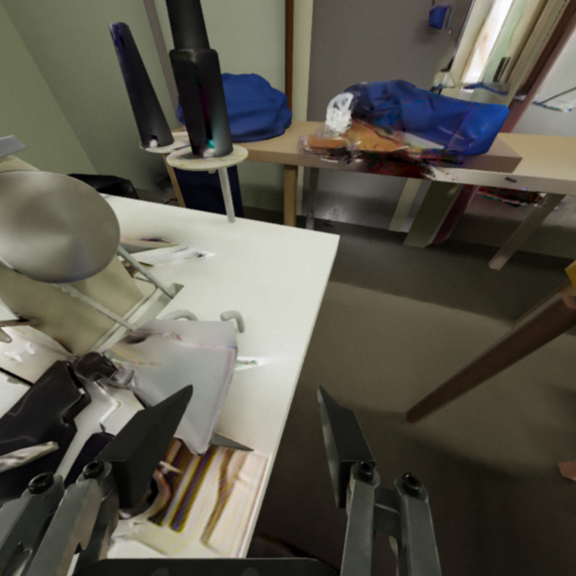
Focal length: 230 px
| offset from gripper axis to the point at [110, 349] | 15.4 centimetres left / 1.2 centimetres down |
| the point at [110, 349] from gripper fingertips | 17.4 centimetres |
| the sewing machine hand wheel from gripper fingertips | 17.0 centimetres |
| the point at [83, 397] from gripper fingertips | 20.7 centimetres |
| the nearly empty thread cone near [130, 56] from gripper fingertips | 40.6 centimetres |
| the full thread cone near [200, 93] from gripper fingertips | 31.3 centimetres |
